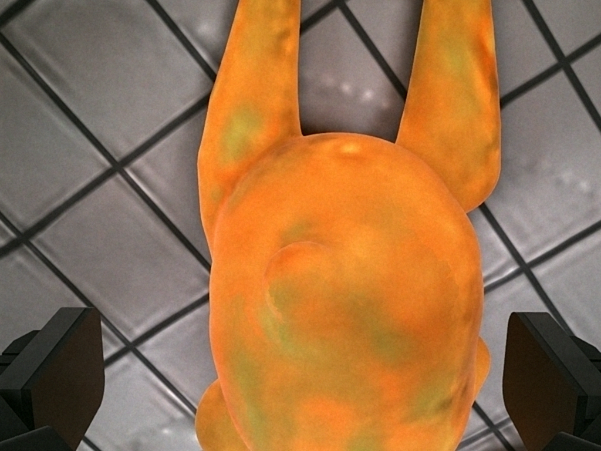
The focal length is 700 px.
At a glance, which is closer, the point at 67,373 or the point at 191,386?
the point at 67,373

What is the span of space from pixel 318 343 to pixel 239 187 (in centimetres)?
4.5

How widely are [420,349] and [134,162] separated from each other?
0.328ft

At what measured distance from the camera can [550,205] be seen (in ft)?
0.656

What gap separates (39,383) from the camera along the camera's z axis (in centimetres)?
11.2

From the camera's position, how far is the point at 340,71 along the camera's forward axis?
0.186 meters

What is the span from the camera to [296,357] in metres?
0.141

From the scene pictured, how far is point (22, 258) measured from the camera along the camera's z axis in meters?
0.211

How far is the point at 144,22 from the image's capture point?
0.181m

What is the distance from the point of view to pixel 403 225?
0.476ft

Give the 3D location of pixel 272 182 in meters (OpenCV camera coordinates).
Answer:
(-0.006, -0.009, 0.153)

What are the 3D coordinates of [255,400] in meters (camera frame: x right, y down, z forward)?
(-0.010, 0.039, 0.155)

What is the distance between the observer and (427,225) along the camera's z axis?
147 mm

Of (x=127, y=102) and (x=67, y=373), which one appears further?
(x=127, y=102)

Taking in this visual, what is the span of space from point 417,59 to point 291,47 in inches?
1.22

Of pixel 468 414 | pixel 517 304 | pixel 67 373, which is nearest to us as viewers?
pixel 67 373

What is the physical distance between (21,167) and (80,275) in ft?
0.121

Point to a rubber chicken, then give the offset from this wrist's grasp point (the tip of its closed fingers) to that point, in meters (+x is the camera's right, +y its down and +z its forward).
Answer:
[328,303], offset (0.005, -0.010, -0.022)
